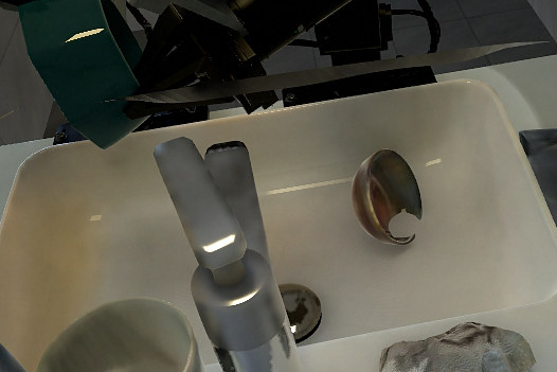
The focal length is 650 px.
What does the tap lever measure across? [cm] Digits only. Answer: 2.5
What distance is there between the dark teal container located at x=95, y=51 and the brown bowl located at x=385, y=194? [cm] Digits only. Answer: 32.2
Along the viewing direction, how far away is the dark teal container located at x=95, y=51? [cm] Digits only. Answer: 44.3
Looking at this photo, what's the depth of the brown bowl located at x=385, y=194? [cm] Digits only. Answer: 67.6
